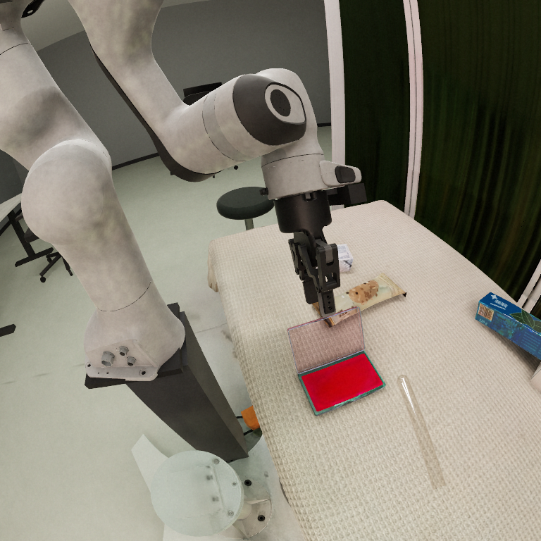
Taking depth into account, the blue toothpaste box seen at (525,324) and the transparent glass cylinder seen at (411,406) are 277 millimeters apart.
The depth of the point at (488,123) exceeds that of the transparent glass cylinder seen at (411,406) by 125 millimeters.
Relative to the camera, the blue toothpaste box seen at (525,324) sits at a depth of 352 millimeters.
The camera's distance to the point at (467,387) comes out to 359 millimeters.
